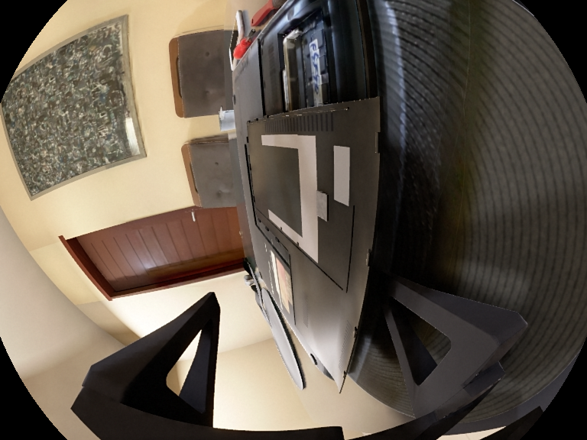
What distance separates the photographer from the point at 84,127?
699mm

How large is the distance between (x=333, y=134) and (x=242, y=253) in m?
1.93

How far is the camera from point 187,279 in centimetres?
168.9

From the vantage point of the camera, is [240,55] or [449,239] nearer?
[449,239]

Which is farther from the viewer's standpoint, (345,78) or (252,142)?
(252,142)

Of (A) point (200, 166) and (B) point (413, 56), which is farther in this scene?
(A) point (200, 166)

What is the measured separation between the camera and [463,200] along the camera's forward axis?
0.221 ft

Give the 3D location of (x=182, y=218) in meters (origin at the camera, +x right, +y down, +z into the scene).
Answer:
(-0.818, -0.014, 1.460)

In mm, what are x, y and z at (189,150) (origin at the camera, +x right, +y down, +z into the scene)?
(-545, -361, 1008)

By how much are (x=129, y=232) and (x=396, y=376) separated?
177.9 centimetres

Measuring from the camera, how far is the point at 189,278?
5.589 ft

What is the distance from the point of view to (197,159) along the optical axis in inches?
41.34

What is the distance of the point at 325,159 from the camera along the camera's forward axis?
10.3 centimetres

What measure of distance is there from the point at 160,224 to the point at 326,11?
1.67 metres

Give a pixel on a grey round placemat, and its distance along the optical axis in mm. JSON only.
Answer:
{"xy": [299, 370], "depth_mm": 475}

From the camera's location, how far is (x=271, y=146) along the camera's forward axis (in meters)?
0.16

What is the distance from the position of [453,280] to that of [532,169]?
0.06m

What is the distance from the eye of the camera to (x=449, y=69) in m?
0.05

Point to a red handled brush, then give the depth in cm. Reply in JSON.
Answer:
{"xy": [257, 18], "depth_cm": 19.9}
